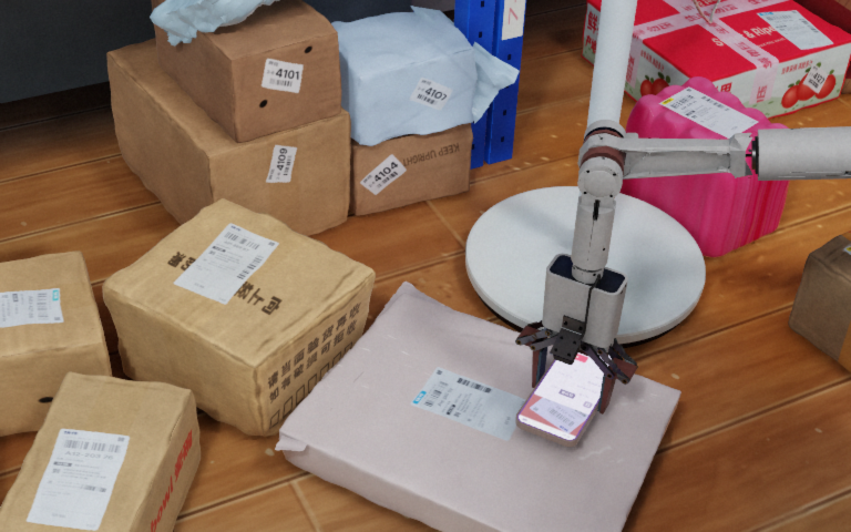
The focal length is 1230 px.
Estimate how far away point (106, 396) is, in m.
1.40
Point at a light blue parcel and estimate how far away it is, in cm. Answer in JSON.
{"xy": [460, 82], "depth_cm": 180.3}
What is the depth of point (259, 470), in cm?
148.5
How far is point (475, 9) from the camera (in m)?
1.81
